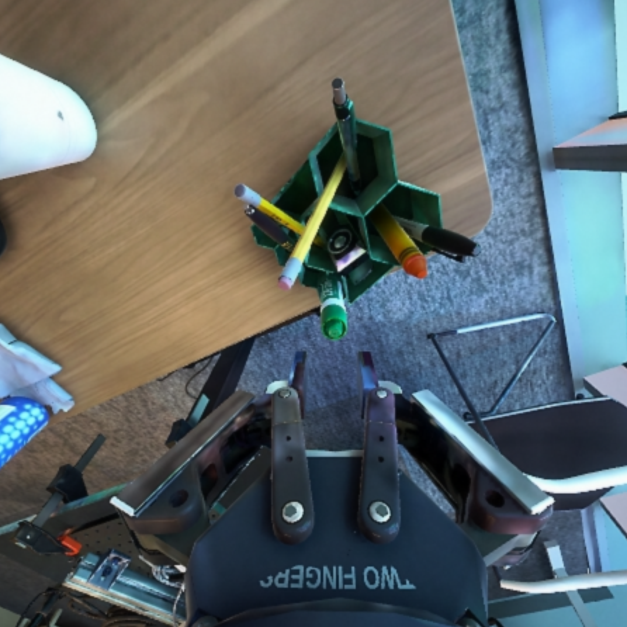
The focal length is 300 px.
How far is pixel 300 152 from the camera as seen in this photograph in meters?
0.27

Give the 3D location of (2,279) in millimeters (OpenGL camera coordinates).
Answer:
(-325, 35, -340)

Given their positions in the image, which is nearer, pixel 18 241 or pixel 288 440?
pixel 288 440

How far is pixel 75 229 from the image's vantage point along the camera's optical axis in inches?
12.28

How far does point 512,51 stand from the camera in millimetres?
798

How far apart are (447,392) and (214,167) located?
1.33 m

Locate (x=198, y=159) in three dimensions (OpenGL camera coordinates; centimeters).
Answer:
(-9.9, 13.4, -27.8)

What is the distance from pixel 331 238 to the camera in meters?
0.25

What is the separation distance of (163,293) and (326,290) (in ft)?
0.63

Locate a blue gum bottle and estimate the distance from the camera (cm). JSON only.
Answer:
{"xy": [4, 428], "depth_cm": 37.1}

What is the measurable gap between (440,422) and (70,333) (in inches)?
16.27

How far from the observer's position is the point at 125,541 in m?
0.53

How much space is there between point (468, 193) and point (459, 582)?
11.41 inches

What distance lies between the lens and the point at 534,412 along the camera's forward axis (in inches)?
30.35

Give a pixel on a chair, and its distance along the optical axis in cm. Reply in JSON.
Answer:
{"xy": [588, 429], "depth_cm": 80.1}

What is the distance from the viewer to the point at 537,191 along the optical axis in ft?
3.08

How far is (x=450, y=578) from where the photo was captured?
0.243 feet

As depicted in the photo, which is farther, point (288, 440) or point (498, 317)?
point (498, 317)

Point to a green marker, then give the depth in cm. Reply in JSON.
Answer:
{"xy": [329, 287], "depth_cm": 25.5}

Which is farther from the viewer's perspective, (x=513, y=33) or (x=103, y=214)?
(x=513, y=33)
